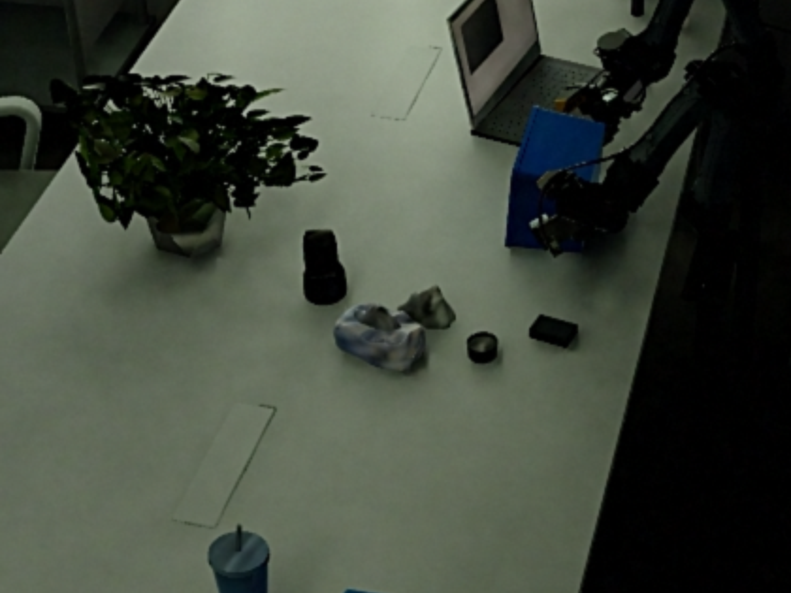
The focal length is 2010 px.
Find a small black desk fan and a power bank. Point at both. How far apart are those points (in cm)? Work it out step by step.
Small black desk fan: pixel (317, 260), depth: about 362.4 cm
Power bank: pixel (552, 330), depth: about 357.8 cm
Difference across the image: about 44.1 cm
Depth difference = 362.4 - 357.8 = 4.6 cm
Total distance = sqrt(difference across the image^2 + depth difference^2) = sqrt(44.1^2 + 4.6^2) = 44.3 cm
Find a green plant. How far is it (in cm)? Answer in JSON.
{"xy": [193, 200], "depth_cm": 372.7}
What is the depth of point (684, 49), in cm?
440.0
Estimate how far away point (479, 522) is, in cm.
321.6
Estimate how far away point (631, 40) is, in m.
3.948
